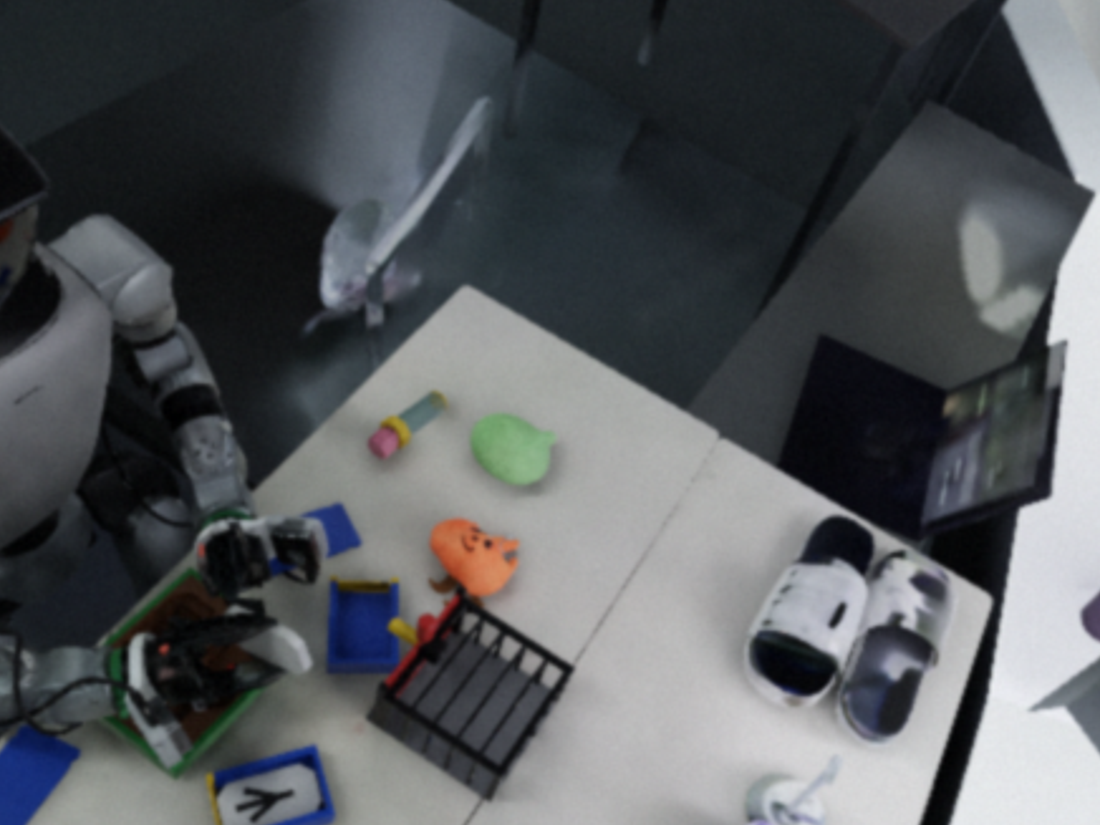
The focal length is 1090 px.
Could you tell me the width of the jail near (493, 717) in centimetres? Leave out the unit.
14.4
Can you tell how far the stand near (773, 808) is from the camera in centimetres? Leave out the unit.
111.9
